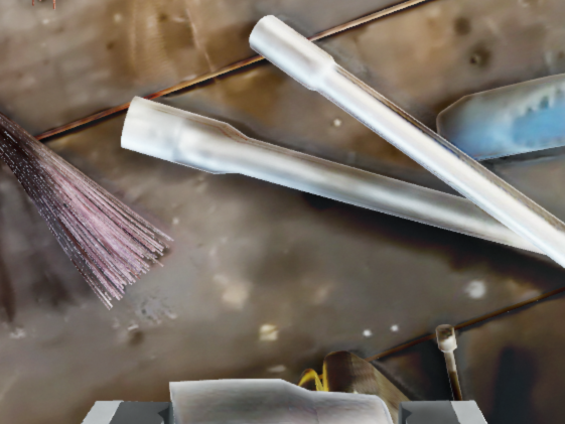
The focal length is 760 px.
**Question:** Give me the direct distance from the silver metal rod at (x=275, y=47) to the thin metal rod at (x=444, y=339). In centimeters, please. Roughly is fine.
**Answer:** 16 centimeters

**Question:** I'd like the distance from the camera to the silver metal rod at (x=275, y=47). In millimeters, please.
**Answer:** 340 millimeters

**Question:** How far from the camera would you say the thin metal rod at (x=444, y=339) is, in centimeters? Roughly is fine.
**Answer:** 37 centimeters

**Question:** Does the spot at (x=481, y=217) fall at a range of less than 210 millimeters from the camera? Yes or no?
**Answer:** no

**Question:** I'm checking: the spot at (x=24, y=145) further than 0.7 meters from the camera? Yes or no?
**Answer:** no

